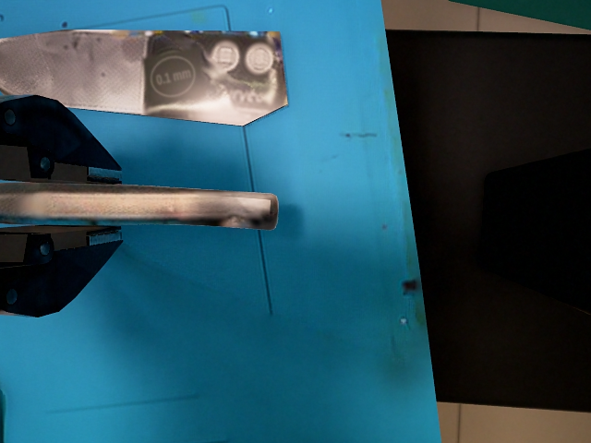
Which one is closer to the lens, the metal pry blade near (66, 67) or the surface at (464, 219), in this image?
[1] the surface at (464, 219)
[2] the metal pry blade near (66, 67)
2
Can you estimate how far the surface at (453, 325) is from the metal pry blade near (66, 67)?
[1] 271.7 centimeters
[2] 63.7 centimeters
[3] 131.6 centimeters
2
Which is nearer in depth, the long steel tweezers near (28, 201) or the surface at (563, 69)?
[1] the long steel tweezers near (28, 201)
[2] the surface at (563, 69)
1
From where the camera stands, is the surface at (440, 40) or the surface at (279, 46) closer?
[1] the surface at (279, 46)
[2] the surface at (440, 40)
1
